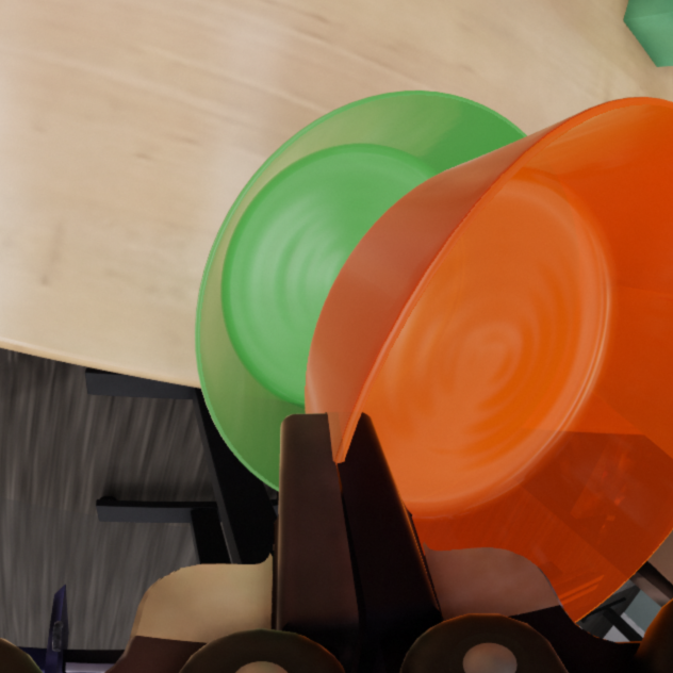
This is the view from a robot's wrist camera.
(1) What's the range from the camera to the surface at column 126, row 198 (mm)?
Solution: approximately 133 mm
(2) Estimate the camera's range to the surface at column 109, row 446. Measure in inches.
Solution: approximately 47.3 in
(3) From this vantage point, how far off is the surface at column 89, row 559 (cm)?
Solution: approximately 129.9 cm
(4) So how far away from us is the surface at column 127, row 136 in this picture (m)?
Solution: approximately 0.127 m
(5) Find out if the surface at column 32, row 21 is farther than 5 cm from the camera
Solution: yep
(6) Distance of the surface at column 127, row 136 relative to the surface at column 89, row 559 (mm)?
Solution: approximately 1564 mm
